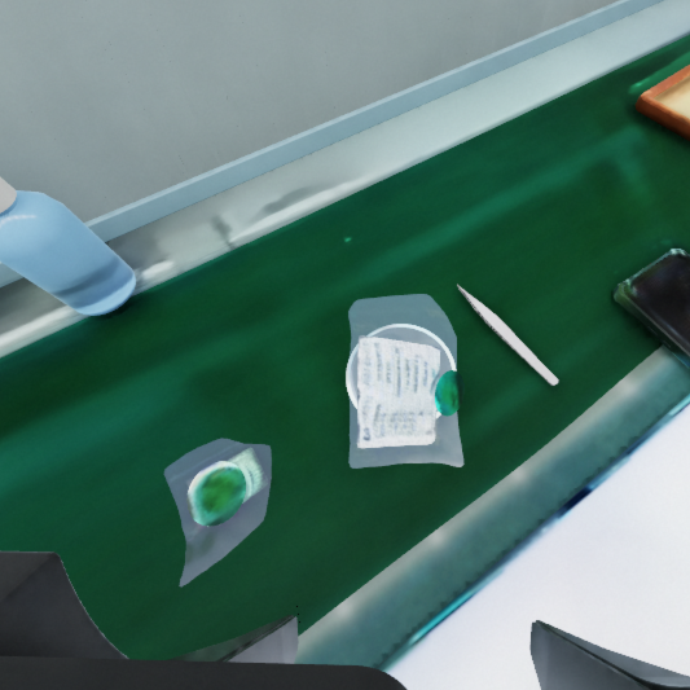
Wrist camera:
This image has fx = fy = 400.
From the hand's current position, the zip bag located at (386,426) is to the left.
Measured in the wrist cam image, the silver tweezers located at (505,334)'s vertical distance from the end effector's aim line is four centimetres up.
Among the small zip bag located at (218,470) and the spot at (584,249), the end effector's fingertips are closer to the small zip bag located at (218,470).
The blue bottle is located thirty-one centimetres from the end effector's fingertips.
